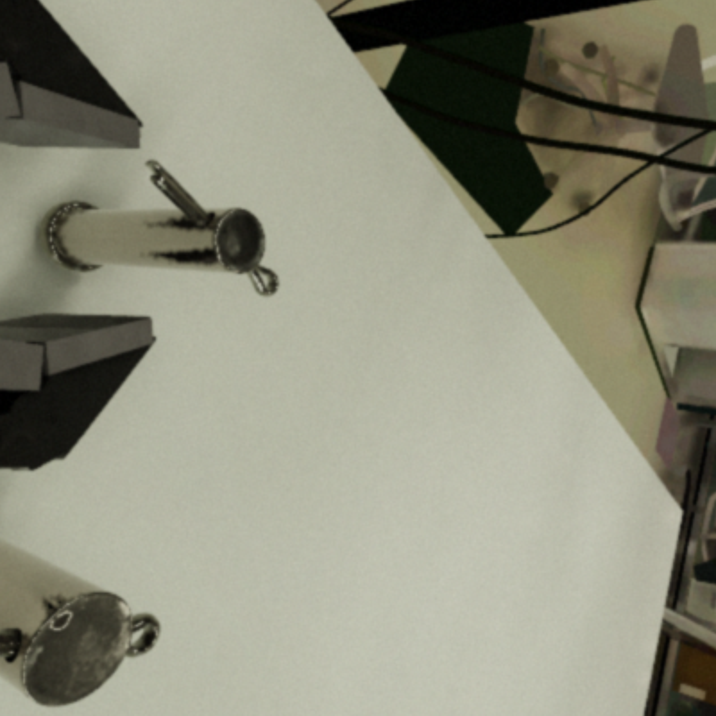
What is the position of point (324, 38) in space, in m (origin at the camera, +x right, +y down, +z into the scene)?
(-0.010, -0.117, 0.243)

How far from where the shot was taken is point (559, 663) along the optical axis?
0.518 m

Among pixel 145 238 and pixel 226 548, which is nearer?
pixel 145 238

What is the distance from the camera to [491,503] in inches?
15.31

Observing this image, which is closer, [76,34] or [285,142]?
[76,34]

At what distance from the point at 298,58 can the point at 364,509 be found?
0.183 meters

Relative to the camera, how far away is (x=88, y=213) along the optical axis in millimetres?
171

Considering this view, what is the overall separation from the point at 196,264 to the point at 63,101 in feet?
0.122

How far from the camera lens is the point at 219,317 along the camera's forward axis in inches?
8.73

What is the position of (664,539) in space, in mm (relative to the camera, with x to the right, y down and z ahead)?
(402, 236, 789)

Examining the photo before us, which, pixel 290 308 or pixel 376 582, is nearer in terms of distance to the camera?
pixel 290 308

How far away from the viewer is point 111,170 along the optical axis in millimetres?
190

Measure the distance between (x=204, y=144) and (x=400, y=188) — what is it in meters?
0.100

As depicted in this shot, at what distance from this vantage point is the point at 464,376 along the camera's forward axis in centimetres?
34.7

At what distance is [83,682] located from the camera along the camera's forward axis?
0.127m

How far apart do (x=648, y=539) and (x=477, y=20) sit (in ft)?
1.912

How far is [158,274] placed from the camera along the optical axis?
20.4cm
